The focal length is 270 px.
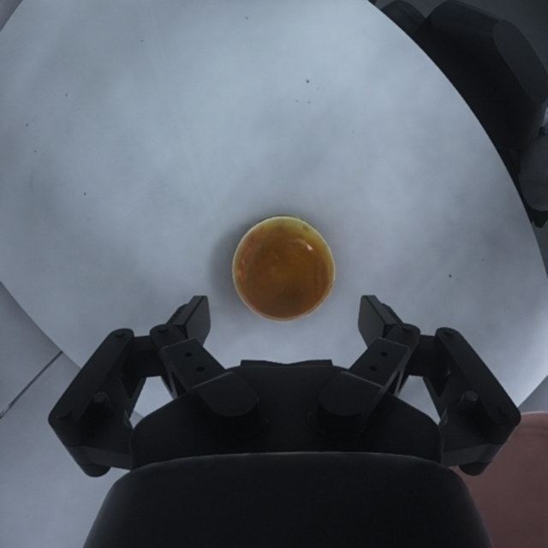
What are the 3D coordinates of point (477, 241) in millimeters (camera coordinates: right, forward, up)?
(238, 252, 38)

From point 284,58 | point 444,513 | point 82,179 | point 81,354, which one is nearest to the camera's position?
point 444,513

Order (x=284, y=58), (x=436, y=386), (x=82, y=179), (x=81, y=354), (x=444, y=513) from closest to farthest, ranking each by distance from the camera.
1. (x=444, y=513)
2. (x=436, y=386)
3. (x=284, y=58)
4. (x=82, y=179)
5. (x=81, y=354)

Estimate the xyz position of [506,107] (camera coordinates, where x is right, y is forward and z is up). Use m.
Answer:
(0.332, 0.229, 0.238)

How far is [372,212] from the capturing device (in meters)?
0.24

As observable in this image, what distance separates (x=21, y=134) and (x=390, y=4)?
614 mm

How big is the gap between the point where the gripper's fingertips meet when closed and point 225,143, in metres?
0.16

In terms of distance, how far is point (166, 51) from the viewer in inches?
7.44

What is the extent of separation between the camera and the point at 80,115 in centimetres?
20.5

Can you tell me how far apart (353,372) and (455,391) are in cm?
4.3

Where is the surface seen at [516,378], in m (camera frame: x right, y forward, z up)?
(0.453, 0.331, -0.196)

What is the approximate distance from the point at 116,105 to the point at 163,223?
0.14 meters

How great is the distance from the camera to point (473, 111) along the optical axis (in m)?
0.29

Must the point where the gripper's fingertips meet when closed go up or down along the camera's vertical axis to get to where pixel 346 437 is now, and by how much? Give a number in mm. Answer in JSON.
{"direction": "down", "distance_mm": 19}

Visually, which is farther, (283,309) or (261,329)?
(261,329)

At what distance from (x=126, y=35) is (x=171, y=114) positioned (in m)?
0.13

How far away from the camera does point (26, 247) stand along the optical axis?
25.1 centimetres

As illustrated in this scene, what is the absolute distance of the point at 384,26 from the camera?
0.18 meters

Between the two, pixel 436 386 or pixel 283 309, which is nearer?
pixel 436 386

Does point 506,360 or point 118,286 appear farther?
point 506,360

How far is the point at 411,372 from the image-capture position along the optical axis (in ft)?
0.33

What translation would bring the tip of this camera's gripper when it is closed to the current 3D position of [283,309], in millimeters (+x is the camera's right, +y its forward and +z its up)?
(2, 55, -8)

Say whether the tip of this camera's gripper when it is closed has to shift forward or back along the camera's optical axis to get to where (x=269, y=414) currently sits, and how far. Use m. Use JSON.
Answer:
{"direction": "back", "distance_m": 0.090}

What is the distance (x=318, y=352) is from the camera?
0.29m

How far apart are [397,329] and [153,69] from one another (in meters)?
0.30

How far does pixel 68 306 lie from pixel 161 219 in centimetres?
18.5

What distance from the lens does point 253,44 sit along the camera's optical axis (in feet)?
0.62
